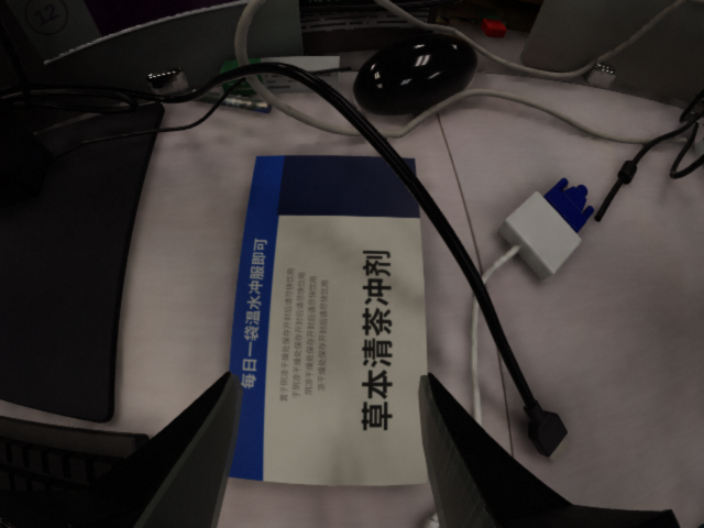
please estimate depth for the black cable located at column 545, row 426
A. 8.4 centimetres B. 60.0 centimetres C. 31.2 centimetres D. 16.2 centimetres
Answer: D. 16.2 centimetres
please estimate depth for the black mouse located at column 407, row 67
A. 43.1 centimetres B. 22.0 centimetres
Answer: B. 22.0 centimetres
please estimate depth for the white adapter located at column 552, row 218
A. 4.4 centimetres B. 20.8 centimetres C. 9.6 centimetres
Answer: B. 20.8 centimetres
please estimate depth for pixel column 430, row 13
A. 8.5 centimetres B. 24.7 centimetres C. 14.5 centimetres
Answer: B. 24.7 centimetres
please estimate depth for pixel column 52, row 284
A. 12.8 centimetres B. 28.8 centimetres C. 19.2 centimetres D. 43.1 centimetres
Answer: C. 19.2 centimetres
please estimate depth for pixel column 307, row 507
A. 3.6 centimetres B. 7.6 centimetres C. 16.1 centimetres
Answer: C. 16.1 centimetres
